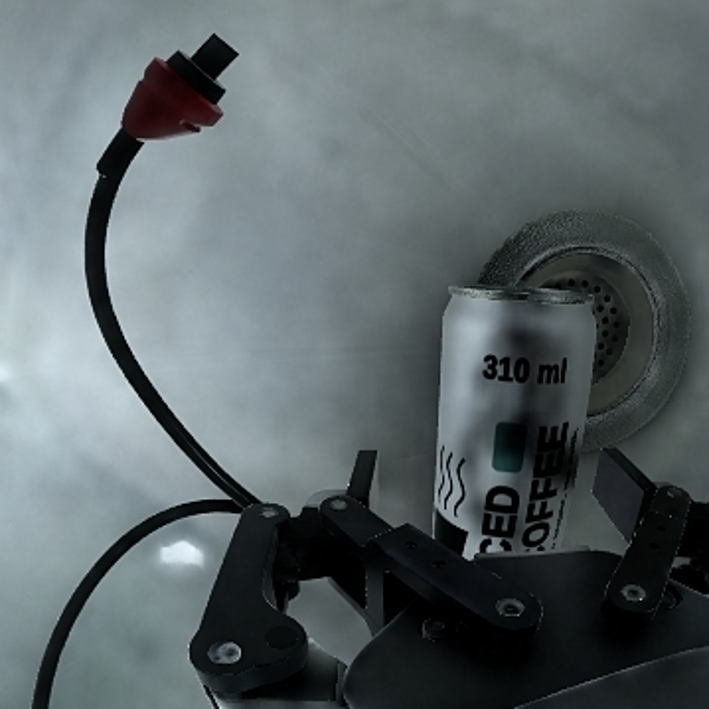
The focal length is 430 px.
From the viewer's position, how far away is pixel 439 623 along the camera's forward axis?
71 millimetres

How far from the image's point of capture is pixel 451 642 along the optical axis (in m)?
0.064

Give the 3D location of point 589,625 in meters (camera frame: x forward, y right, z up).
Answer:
(0.062, 0.044, -0.053)

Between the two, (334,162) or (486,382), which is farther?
(334,162)

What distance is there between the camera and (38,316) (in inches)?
8.13

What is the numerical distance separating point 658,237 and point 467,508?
14.9 centimetres

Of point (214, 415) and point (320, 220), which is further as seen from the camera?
point (214, 415)

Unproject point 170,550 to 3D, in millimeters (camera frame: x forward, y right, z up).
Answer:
(207, -105, -106)

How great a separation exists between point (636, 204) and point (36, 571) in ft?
1.073

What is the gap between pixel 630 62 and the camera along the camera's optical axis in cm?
11.5

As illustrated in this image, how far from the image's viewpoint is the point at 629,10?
0.295 ft

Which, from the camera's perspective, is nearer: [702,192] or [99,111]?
[702,192]

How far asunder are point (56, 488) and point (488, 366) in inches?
9.37

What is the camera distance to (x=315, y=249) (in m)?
0.180

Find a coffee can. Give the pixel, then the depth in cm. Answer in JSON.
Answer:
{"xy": [500, 405], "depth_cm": 13.0}

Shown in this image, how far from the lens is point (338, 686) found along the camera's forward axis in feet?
0.198

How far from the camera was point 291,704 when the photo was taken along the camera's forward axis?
5.6cm

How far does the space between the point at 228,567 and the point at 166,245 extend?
0.156m
